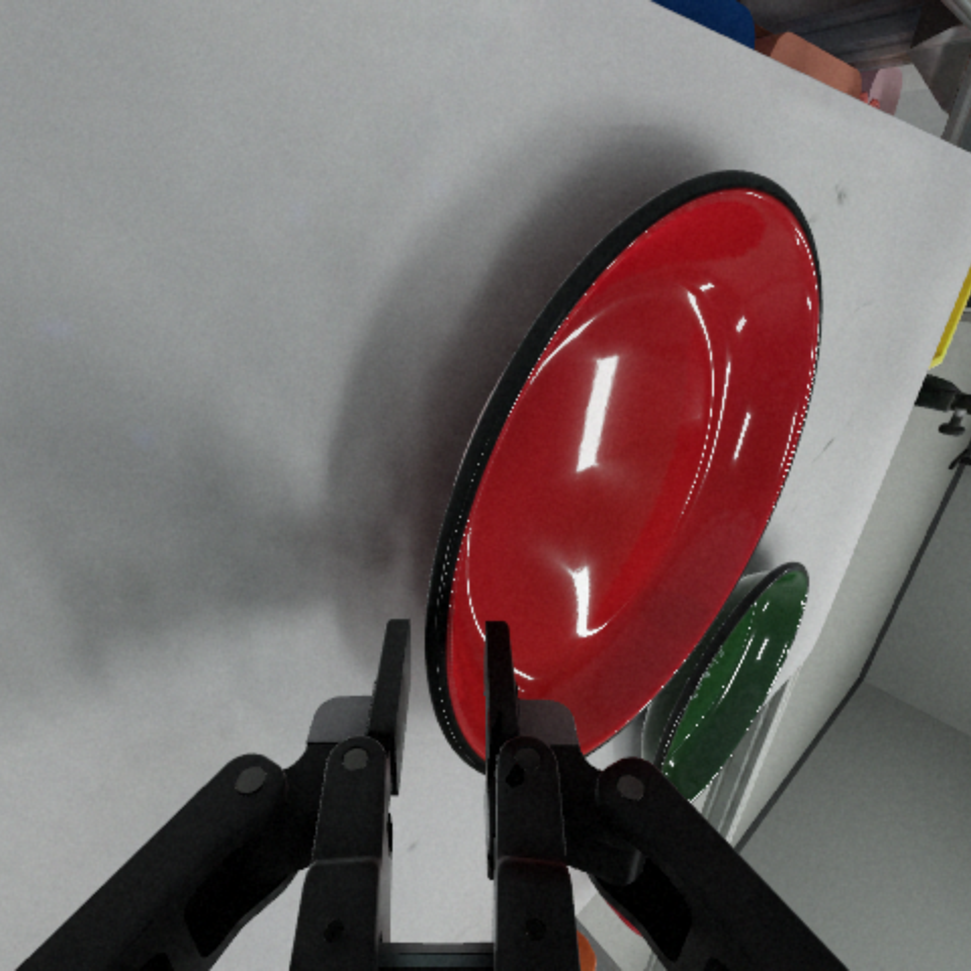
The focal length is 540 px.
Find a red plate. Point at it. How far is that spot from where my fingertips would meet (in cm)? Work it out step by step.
Where the fingertips would meet: at (447, 648), depth ≈ 15.1 cm
Red plate: at (664, 512), depth ≈ 28.6 cm
Ahead = object depth − fingertip depth = 28.6 − 15.1 = 13.5 cm
Right of the fingertips ≈ 11.2 cm
Down from the fingertips ≈ -3.1 cm
Distance = √(ahead² + right² + down²) = √(13.5² + 11.2² + (-3.1)²) = 17.8 cm
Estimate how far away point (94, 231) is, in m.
0.10
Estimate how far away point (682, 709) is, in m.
0.34
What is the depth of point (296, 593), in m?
0.15
